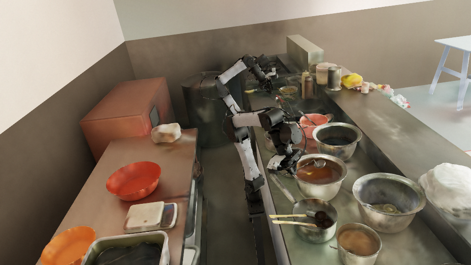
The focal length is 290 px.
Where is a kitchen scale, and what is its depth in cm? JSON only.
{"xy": [135, 222], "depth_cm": 135.4}
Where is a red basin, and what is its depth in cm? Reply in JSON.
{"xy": [140, 179], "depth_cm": 171.6}
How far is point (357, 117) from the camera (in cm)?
180.1
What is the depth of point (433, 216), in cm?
114.8
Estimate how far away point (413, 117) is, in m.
1.72
